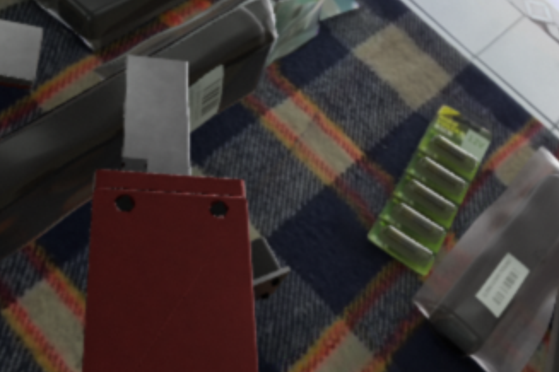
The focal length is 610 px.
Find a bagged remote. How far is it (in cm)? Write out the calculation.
Location: (481, 313)
Opposite edges: (470, 228), (556, 293)
Span in the image = √((556 − 470)² + (293 − 228)²) = 108 px
Actual span ≈ 7.5 cm
Distance = focal length × actual span ÷ span in the image = 610 × 7.5 ÷ 108 = 42.4 cm
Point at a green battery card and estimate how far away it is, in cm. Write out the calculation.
Location: (429, 202)
Opposite edges: (401, 172), (459, 204)
Span in the image = √((459 − 401)² + (204 − 172)²) = 66 px
Actual span ≈ 4.9 cm
Distance = focal length × actual span ÷ span in the image = 610 × 4.9 ÷ 66 = 45.3 cm
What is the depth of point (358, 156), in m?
0.45
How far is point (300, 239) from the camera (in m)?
0.41
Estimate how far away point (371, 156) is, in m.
0.45
